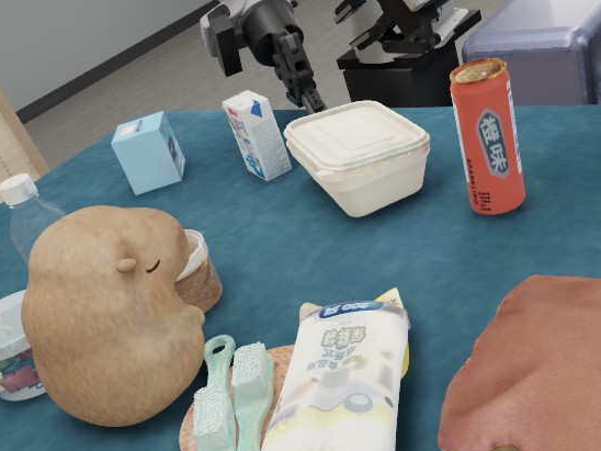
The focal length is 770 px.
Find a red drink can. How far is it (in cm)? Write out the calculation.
Pixel: (474, 90)
Opposite edges: (476, 60), (497, 215)
Size in the image = √((497 - 476)² + (215 - 60)²) = 156 px
Real size ≈ 15.5 cm
Depth = focal length × real size / size in the image = 770 × 15.5 / 156 = 76.5 cm
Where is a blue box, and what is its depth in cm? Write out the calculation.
Pixel: (143, 144)
Opposite edges: (134, 120), (163, 186)
Size in the image = √((163 - 134)² + (186 - 120)²) = 72 px
Real size ≈ 10.6 cm
Depth = focal length × real size / size in the image = 770 × 10.6 / 72 = 113.4 cm
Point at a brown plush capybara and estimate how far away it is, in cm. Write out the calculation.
Pixel: (120, 356)
Opposite edges: (88, 207), (135, 423)
Size in the image = √((135 - 88)² + (423 - 207)²) = 221 px
Real size ≈ 18.5 cm
Depth = focal length × real size / size in the image = 770 × 18.5 / 221 = 64.5 cm
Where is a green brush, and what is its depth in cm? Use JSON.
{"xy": [222, 450], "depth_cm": 59.1}
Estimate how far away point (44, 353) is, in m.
0.62
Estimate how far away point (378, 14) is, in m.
1.22
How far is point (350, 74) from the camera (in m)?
1.30
